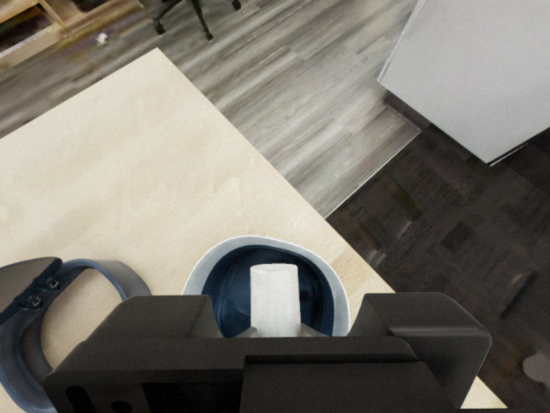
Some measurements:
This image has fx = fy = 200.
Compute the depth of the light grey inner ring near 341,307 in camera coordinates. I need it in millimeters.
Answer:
approximately 165 mm
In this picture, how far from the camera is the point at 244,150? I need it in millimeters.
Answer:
approximately 314 mm
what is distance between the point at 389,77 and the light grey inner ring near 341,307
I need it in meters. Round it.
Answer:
approximately 1.50 m
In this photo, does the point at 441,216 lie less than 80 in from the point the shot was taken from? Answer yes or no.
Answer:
yes
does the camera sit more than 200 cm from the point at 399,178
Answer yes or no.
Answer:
no
